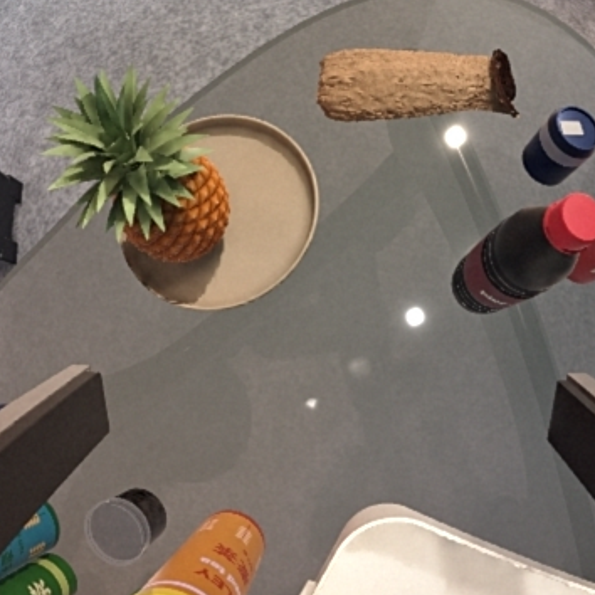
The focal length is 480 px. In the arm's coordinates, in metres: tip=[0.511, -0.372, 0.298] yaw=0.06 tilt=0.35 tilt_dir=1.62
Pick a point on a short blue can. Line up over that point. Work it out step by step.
Short blue can: pixel (557, 135)
Where the gripper would land: (334, 382)
Offset right in the picture ≈ 0.197 m
Offset up in the picture ≈ 0.220 m
Picture right, in the arm's axes = (cos(yaw), sin(yaw)) = (cos(0.06), sin(0.06)) = (0.998, 0.060)
Picture up, in the arm's axes = (-sin(yaw), cos(yaw)) = (-0.060, 0.998)
Move = offset right × picture right + offset up × picture up = 0.197 × (0.998, 0.060) + 0.220 × (-0.060, 0.998) = (0.183, 0.231) m
New position = tip + move = (0.511, -0.372) + (0.183, 0.231) = (0.694, -0.141) m
Distance to move = √(0.183² + 0.231²) = 0.295 m
Lined up before the move (within 0.02 m)? 0.295 ≥ 0.02, so no
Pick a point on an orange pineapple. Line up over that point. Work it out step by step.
Orange pineapple: pixel (172, 222)
Where the gripper would land: (334, 382)
Offset right in the picture ≈ -0.124 m
Offset up in the picture ≈ 0.118 m
Picture right, in the arm's axes = (cos(yaw), sin(yaw)) = (cos(0.06), sin(0.06)) = (0.998, 0.060)
Picture up, in the arm's axes = (-sin(yaw), cos(yaw)) = (-0.060, 0.998)
Move = offset right × picture right + offset up × picture up = -0.124 × (0.998, 0.060) + 0.118 × (-0.060, 0.998) = (-0.131, 0.110) m
New position = tip + move = (0.511, -0.372) + (-0.131, 0.110) = (0.380, -0.262) m
Distance to move = √((-0.131)² + 0.110²) = 0.171 m
Lined up before the move (within 0.02 m)? 0.171 ≥ 0.02, so no
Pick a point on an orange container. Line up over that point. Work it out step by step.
Orange container: pixel (226, 553)
Where the gripper would land: (334, 382)
Offset right in the picture ≈ -0.080 m
Offset up in the picture ≈ -0.130 m
Picture right, in the arm's axes = (cos(yaw), sin(yaw)) = (cos(0.06), sin(0.06)) = (0.998, 0.060)
Picture up, in the arm's axes = (-sin(yaw), cos(yaw)) = (-0.060, 0.998)
Move = offset right × picture right + offset up × picture up = -0.080 × (0.998, 0.060) + (-0.130) × (-0.060, 0.998) = (-0.072, -0.135) m
New position = tip + move = (0.511, -0.372) + (-0.072, -0.135) = (0.439, -0.507) m
Distance to move = √((-0.072)² + (-0.135)²) = 0.153 m
Lined up before the move (within 0.02 m)? 0.153 ≥ 0.02, so no
